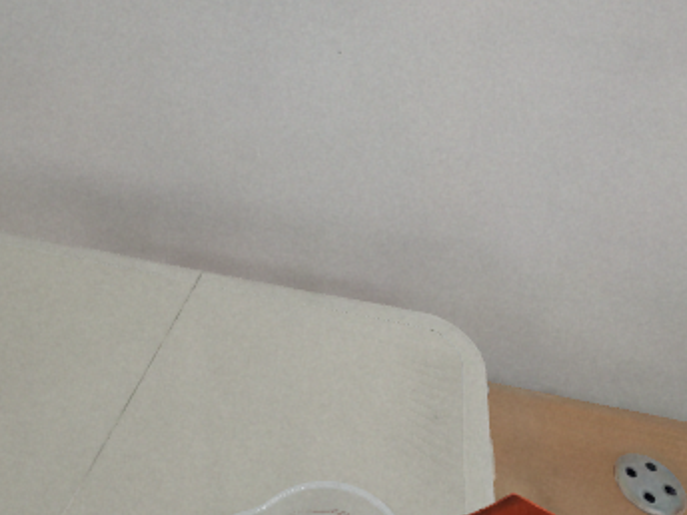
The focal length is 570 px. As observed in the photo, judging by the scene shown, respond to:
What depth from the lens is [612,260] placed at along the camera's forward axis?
25.87 inches

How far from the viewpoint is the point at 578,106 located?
551mm

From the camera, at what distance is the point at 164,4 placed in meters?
0.55

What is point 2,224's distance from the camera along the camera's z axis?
2.529 ft

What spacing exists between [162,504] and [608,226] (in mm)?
517

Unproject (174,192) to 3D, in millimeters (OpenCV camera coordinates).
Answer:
(-207, -83, 694)

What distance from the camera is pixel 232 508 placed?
38.7 centimetres

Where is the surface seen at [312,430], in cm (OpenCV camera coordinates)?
(-2.3, 12.5, 43.7)

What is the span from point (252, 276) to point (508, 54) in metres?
0.42

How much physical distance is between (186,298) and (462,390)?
0.26 meters

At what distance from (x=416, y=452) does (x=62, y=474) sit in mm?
240

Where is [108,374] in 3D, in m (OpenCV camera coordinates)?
(-0.180, 0.087, 0.452)

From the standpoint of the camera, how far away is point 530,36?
20.31 inches

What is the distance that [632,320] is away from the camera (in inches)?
27.82

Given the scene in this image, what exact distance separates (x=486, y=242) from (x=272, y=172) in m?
0.27

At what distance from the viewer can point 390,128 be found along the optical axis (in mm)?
597

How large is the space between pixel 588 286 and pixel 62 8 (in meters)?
0.67

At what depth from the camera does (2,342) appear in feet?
1.52
